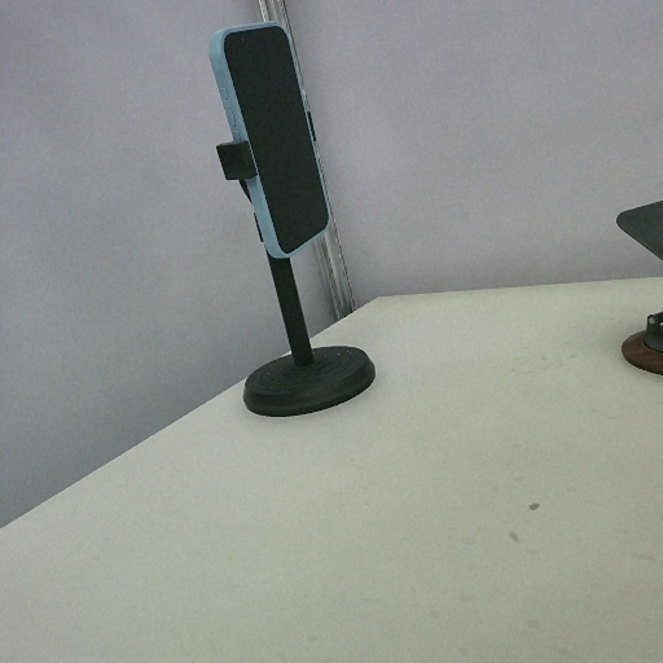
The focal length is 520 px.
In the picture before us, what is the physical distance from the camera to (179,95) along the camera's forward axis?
54.7 centimetres

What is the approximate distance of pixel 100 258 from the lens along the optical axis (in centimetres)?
46.9

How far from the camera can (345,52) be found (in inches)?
24.68

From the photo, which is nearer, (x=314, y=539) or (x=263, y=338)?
(x=314, y=539)

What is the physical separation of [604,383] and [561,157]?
30.4 cm

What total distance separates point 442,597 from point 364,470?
0.10 metres

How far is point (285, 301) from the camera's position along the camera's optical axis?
1.365 ft

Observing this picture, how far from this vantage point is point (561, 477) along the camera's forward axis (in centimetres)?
25.3

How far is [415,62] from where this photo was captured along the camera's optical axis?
0.59m

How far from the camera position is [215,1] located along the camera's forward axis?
23.35 inches

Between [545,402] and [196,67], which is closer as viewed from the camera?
[545,402]

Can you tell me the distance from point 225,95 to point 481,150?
13.77 inches

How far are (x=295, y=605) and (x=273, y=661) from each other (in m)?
0.03

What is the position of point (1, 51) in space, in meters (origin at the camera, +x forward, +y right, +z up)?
(0.407, -0.259, 0.220)

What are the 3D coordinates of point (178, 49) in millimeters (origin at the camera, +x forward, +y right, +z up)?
(547, -162, 298)

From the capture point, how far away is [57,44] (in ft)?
1.45

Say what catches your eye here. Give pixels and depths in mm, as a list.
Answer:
- light blue phone [282, 154]: 369 mm

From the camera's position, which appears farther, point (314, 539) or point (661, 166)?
point (661, 166)
